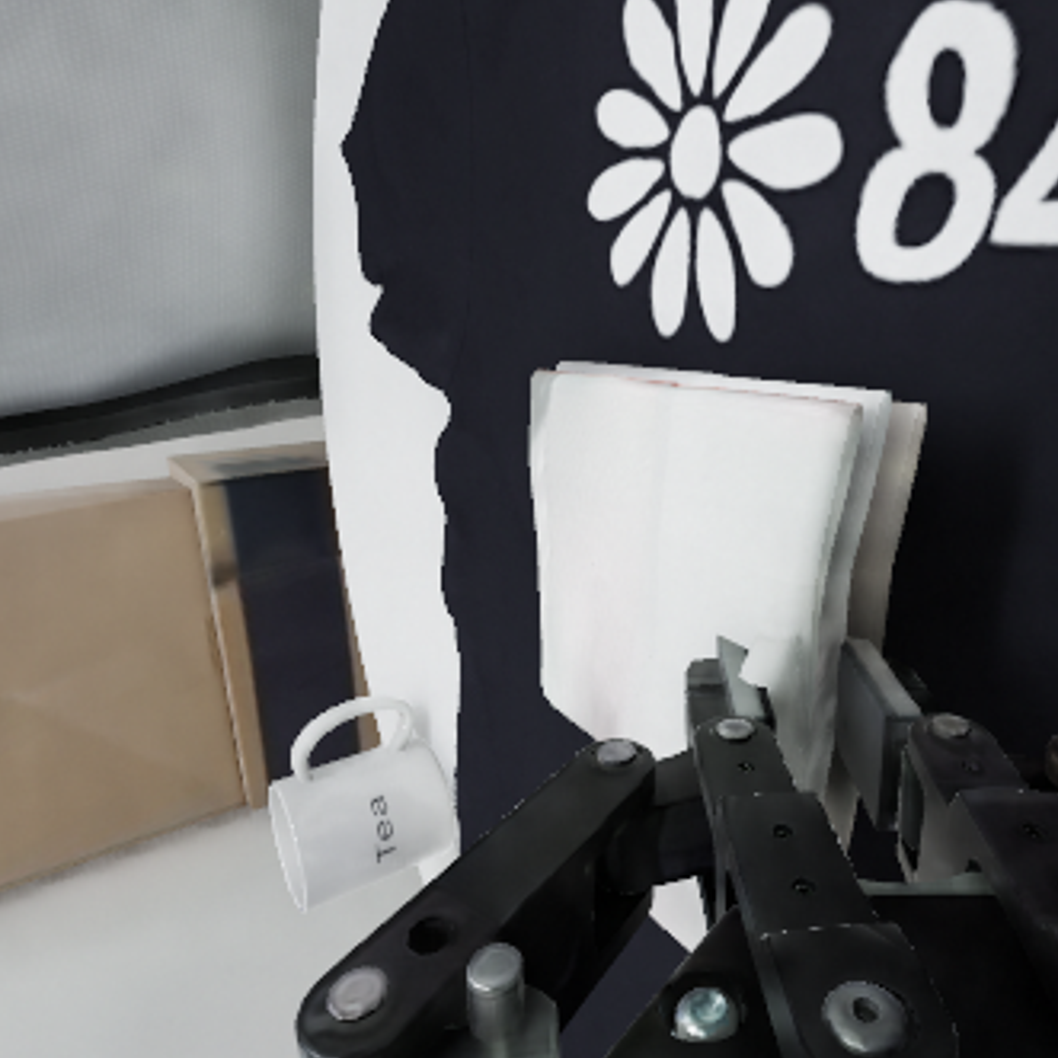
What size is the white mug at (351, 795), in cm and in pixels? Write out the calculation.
True size ≈ 11.1 cm
Edges: (318, 716), (387, 878)
Apparent size = √((387 - 318)² + (878 - 716)²) = 176 px
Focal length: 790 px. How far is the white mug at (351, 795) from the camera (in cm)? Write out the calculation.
Distance from the camera = focal length · true size / apparent size = 790 · 11.1 / 176 = 49.8 cm
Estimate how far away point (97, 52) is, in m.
0.446
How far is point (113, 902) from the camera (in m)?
1.126
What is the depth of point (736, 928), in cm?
8.6
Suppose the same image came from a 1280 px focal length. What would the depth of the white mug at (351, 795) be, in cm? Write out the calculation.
Distance from the camera = focal length · true size / apparent size = 1280 · 11.1 / 176 = 80.7 cm
